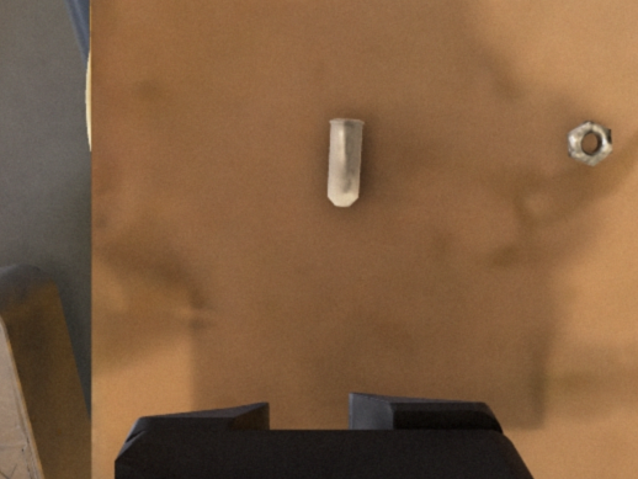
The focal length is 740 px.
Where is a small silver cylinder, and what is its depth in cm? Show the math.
Pixel: (338, 159)
Edge pixels: (340, 206), (347, 119)
Span in pixels = √((347 − 340)² + (206 − 119)²) = 87 px
Actual span ≈ 2.5 cm
Distance = focal length × actual span / span in pixels = 740 × 2.5 / 87 = 21.3 cm
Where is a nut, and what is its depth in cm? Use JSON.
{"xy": [578, 150], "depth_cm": 21.8}
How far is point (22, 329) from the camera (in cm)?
90.4
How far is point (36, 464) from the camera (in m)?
0.883
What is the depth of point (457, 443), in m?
0.129
